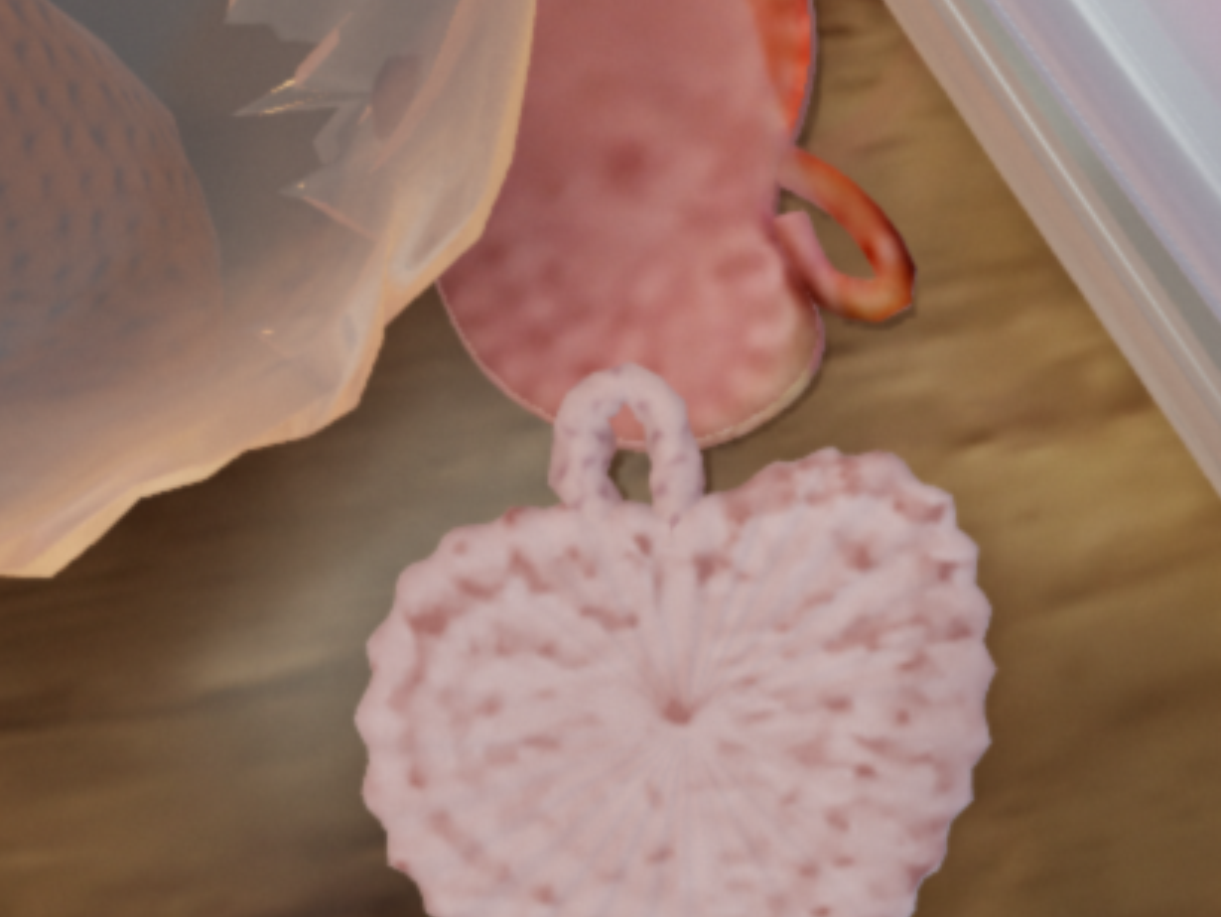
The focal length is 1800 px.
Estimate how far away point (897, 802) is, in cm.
14.1
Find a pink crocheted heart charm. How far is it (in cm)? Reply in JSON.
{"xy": [766, 745], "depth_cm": 14.1}
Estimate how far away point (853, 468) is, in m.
0.144
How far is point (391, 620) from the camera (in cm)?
14.4
